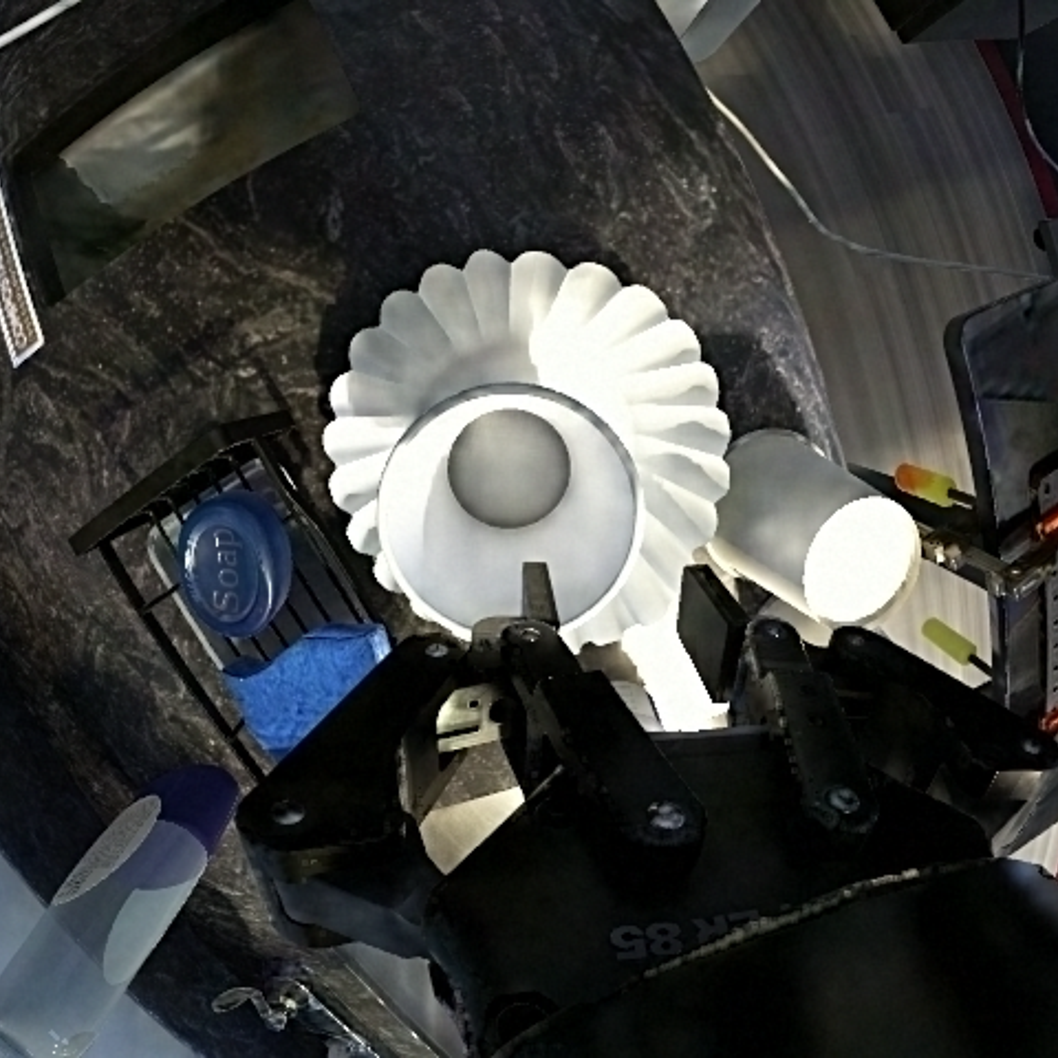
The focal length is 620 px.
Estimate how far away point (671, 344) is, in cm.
26.3
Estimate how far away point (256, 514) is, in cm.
28.5
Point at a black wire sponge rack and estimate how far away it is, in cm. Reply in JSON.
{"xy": [146, 510], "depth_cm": 30.8}
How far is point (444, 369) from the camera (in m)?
0.31
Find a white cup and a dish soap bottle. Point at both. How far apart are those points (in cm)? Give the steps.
White cup: at (474, 488), depth ≈ 30.4 cm
Dish soap bottle: at (93, 959), depth ≈ 22.0 cm
Difference in the image plane ≈ 30.9 cm
Depth difference = 30.4 − 22.0 = 8.4 cm
Straight-line distance = √(difference in the image plane² + depth difference²) = √(30.9² + 8.4²) = 32.0 cm
